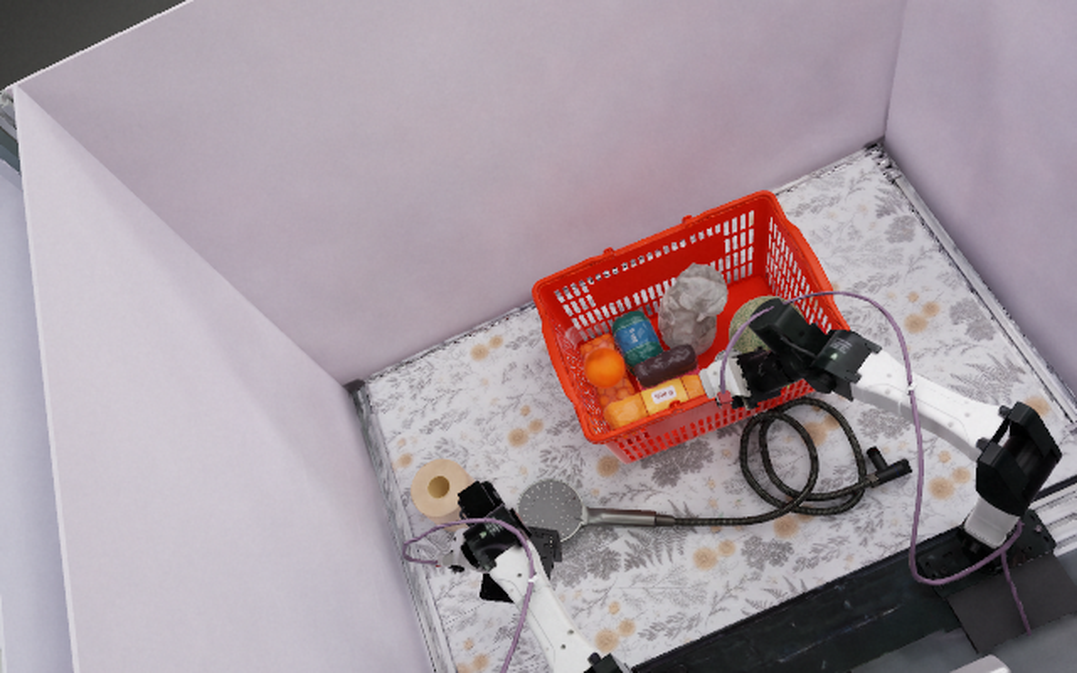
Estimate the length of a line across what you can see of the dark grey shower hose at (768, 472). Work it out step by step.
Actual span ≈ 19.5 cm
Endpoints: (761, 412), (774, 519)
Span in the image = √((774 − 761)² + (519 − 412)²) = 108 px
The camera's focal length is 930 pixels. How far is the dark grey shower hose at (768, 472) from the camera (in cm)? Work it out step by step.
Depth = focal length × actual span ÷ span in the image = 930 × 19.5 ÷ 108 = 167.9 cm
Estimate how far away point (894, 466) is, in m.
1.541
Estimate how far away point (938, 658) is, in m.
1.443
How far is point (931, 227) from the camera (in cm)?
176.6
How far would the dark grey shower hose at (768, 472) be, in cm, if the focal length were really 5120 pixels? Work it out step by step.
Depth = focal length × actual span ÷ span in the image = 5120 × 19.5 ÷ 108 = 924.4 cm
